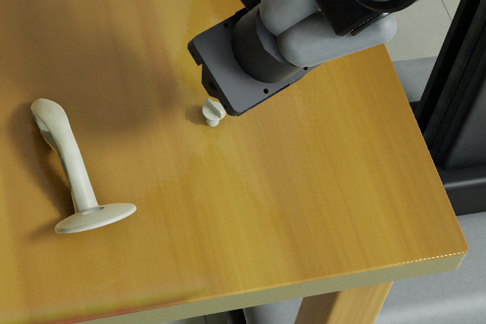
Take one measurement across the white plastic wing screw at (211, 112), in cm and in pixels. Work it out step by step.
Real size ≈ 2.0 cm
Edge pixels: (202, 108), (222, 118)
Size in the image = √((222 − 202)² + (118 − 108)²) = 22 px
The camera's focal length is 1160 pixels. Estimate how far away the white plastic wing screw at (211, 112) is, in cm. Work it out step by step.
Distance from the camera = focal length × real size / size in the image = 1160 × 2.0 / 22 = 105.5 cm
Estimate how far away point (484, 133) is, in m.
1.551
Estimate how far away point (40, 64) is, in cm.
100.1
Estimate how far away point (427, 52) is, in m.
2.105
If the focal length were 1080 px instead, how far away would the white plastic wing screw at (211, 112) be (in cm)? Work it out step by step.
Distance from the camera = focal length × real size / size in the image = 1080 × 2.0 / 22 = 98.2 cm
